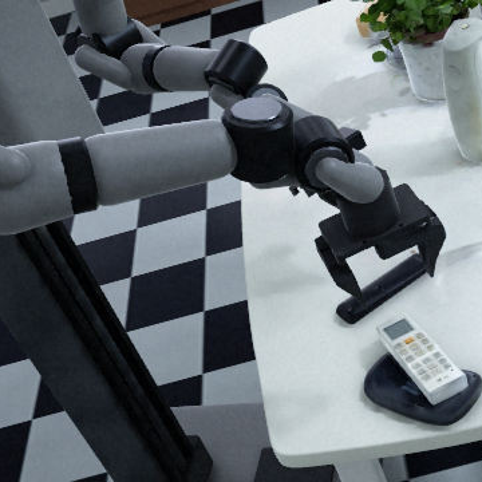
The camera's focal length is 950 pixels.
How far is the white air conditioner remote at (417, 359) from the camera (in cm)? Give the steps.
True size ≈ 4.7 cm
Edge pixels: (404, 370), (436, 345)
Size in pixels = √((436 − 404)² + (370 − 345)²) = 41 px
Distance from the camera = focal length × true size ÷ size in pixels = 950 × 4.7 ÷ 41 = 108.9 cm
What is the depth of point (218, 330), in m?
2.391
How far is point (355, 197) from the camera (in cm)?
89.6
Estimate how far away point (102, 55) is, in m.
1.343
